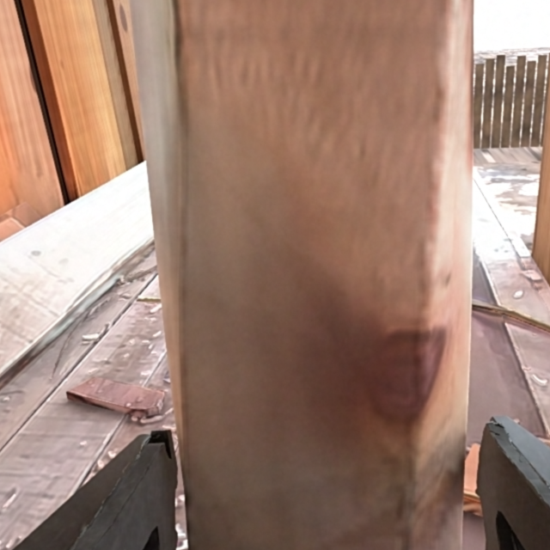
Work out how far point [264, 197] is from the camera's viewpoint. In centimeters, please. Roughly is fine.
Around 8 centimetres.
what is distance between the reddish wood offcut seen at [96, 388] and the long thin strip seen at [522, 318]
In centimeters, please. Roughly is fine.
I get 44 centimetres.
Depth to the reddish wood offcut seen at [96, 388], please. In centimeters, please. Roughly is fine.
It's roughly 57 centimetres from the lens.
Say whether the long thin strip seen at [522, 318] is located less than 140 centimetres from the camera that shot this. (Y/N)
Y
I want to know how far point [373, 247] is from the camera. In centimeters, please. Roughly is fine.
I'd say 8 centimetres.
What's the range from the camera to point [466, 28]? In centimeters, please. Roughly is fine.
I'd estimate 8 centimetres.
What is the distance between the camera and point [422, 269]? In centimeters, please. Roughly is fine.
Roughly 8 centimetres from the viewpoint.
